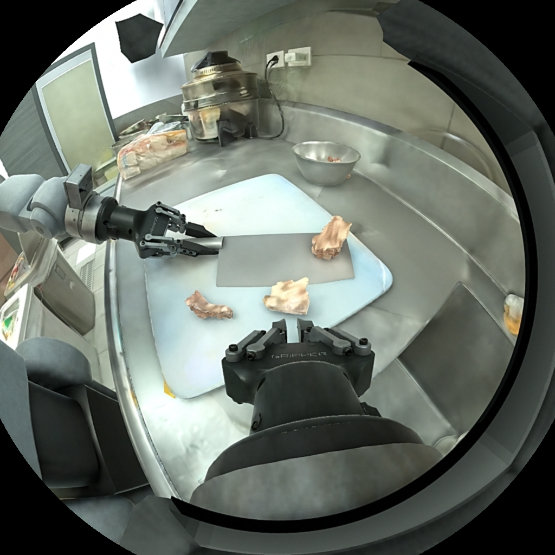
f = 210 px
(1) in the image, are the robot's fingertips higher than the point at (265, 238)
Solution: no
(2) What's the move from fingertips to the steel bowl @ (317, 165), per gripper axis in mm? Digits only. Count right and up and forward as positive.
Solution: (+72, +269, +211)
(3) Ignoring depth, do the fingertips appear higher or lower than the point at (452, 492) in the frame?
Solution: higher
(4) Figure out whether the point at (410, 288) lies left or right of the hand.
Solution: right
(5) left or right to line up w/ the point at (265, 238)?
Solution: left
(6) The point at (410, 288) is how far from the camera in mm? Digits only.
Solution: 296
